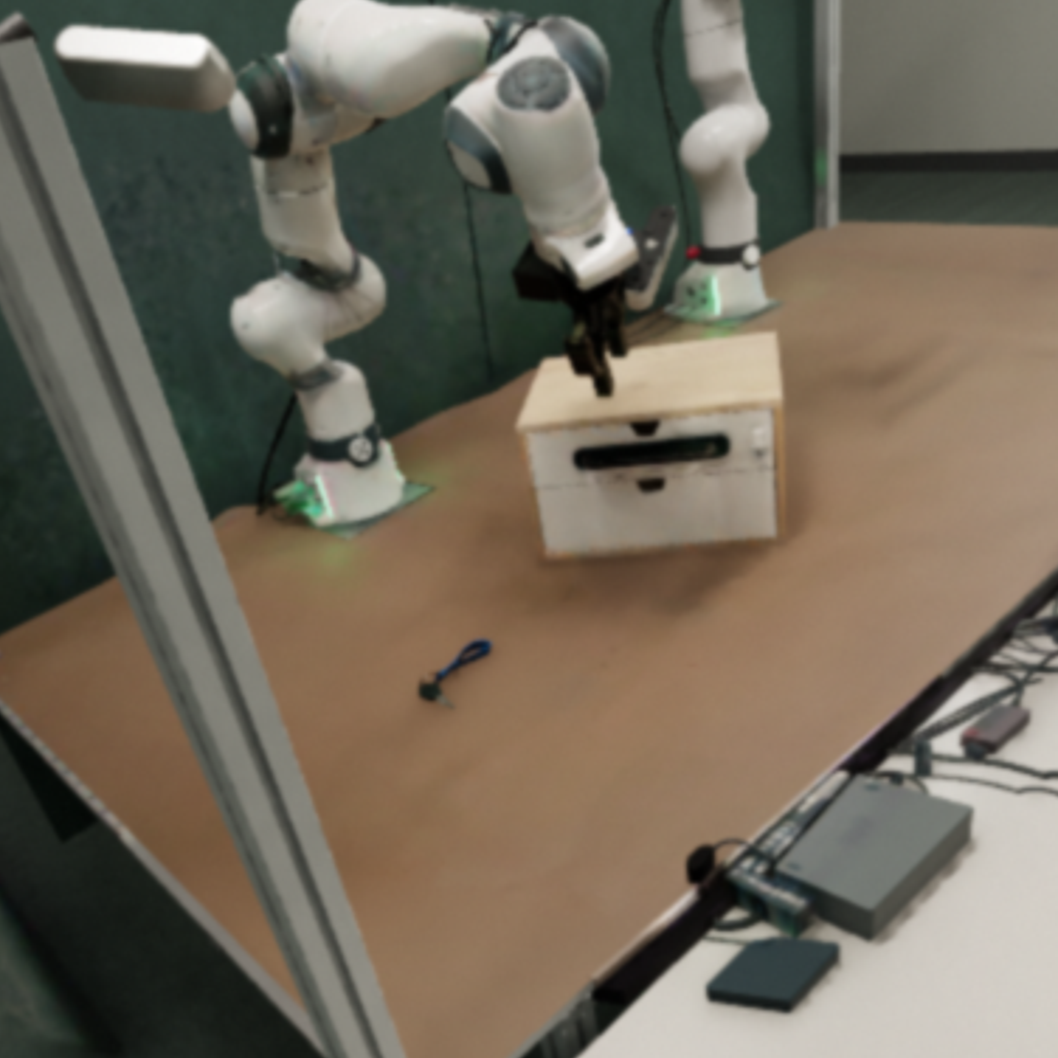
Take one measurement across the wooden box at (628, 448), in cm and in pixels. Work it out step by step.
True size ≈ 34.6 cm
Edge pixels: (521, 456), (784, 437)
Size in pixels = sqrt((784 - 521)^2 + (456 - 437)^2) = 264 px
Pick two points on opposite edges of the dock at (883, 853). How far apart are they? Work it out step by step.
True size ≈ 11.0 cm
Edge pixels: (830, 805), (924, 889)
Size in pixels = sqrt((924 - 830)^2 + (889 - 805)^2) = 126 px
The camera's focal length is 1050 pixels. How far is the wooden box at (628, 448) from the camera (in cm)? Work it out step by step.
Distance from the camera = focal length * true size / size in pixels = 1050 * 34.6 / 264 = 137.6 cm
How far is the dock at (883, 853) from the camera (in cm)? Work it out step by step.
Distance from the camera = focal length * true size / size in pixels = 1050 * 11.0 / 126 = 91.7 cm
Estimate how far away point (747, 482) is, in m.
1.396
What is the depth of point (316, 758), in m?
1.241
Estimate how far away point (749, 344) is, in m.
1.495
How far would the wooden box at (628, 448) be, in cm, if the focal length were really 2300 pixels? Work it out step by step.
Distance from the camera = focal length * true size / size in pixels = 2300 * 34.6 / 264 = 301.4 cm
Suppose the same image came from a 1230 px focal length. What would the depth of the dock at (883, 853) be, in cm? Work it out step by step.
Distance from the camera = focal length * true size / size in pixels = 1230 * 11.0 / 126 = 107.4 cm
